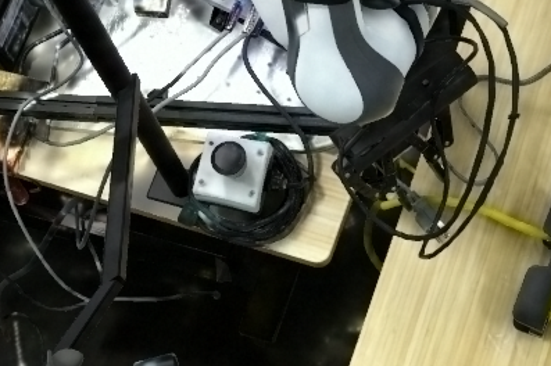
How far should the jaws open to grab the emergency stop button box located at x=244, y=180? Roughly 0.10 metres.
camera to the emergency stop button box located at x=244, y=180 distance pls Roughly 1.27 metres.
